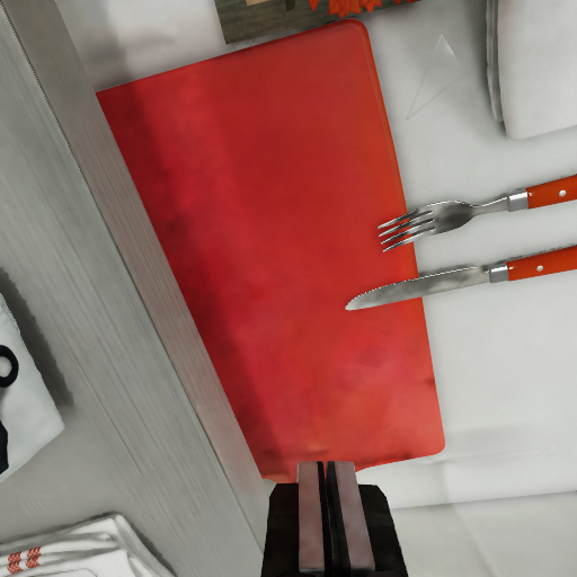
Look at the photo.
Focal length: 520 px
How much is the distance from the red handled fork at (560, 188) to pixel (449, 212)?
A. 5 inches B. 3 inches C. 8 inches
B.
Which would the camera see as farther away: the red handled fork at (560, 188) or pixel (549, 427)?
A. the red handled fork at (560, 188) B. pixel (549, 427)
B.
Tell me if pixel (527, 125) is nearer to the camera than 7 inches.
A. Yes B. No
B.
